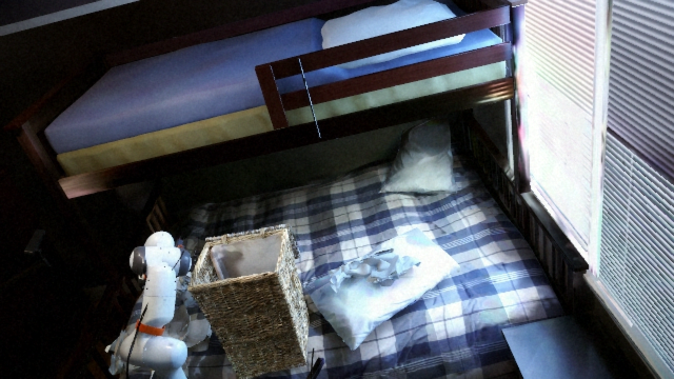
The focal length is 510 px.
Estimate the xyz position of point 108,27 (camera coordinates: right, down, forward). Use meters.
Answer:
(-1.364, -0.967, 3.069)

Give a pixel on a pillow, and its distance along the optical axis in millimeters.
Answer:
(432,161), 3071 millimeters

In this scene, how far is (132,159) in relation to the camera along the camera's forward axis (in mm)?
2348

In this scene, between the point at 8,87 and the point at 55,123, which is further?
the point at 8,87

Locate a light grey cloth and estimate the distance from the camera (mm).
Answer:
(390, 263), 2283 mm

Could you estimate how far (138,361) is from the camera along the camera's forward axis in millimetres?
1772

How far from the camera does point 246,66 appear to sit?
2.404 metres

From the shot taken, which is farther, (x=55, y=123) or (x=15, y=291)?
(x=15, y=291)

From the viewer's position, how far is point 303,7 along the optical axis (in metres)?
3.016

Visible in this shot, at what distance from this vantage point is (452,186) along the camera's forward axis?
294.8 cm

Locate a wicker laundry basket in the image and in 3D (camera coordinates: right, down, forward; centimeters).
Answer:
(255, 325), at (-32.7, 54.7, 205.6)

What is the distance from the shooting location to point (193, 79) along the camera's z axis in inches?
94.76

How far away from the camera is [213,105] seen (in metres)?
2.257

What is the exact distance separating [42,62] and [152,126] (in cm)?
139.6

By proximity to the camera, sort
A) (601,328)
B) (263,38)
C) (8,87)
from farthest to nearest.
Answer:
(8,87) > (263,38) > (601,328)

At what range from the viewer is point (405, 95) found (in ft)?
7.457

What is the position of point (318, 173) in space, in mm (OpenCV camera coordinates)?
(-131, -116, 3657)

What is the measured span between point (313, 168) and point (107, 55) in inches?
58.49

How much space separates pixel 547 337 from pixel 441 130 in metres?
1.612

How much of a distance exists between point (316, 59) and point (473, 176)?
55.47 inches
